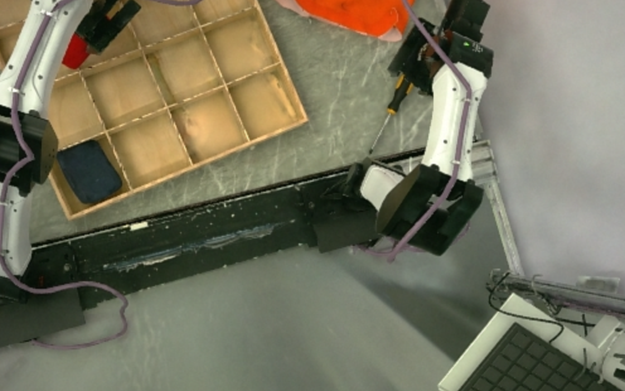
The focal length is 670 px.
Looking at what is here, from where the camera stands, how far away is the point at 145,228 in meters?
1.196

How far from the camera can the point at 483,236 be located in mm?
1328

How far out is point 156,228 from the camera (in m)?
1.200

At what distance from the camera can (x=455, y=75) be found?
907mm

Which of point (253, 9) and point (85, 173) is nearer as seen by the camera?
point (85, 173)

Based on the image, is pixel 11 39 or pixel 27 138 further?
pixel 11 39

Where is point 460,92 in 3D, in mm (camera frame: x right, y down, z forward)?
(197, -137, 897)

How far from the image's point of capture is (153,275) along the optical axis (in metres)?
1.192

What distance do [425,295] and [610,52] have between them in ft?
1.866

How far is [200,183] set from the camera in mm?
1221

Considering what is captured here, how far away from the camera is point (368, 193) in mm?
1081

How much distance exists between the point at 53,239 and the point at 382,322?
0.617 m

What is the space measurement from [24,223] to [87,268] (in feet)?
0.822

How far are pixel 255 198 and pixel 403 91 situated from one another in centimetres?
34.8

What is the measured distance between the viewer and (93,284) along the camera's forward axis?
99.8 cm

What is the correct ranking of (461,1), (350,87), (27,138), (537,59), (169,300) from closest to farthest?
(27,138) < (461,1) < (537,59) < (169,300) < (350,87)

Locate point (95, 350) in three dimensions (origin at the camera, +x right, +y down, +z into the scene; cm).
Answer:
(-37.7, 26.8, 117.0)
